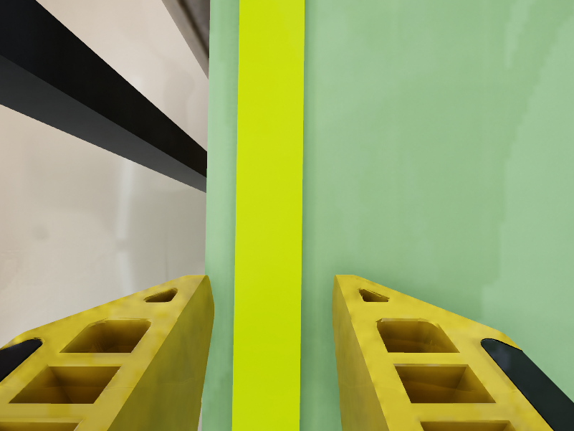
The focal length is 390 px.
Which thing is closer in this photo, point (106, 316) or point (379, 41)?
point (106, 316)

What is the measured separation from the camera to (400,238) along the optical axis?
0.356ft

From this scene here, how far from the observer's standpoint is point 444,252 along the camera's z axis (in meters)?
0.108

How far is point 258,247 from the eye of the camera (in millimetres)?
108

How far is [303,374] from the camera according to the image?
0.108 metres

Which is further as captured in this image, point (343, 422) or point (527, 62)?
point (527, 62)

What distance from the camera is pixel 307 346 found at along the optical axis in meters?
0.108

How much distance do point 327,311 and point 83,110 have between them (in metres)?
0.224

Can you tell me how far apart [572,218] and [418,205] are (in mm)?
43

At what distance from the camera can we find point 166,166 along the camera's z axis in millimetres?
456

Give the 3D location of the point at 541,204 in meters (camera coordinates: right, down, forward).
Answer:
(0.071, -0.003, 0.108)

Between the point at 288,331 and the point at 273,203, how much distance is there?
35 millimetres

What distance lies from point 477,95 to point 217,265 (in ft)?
0.285

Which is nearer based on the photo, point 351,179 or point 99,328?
point 99,328

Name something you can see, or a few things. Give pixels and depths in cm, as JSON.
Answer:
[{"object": "yellow tape strip", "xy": [270, 330], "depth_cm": 10.7}]

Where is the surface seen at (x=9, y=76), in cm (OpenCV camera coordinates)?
(-13.8, -6.9, 19.9)

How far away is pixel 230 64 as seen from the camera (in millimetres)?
112

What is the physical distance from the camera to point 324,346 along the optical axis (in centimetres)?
10.8
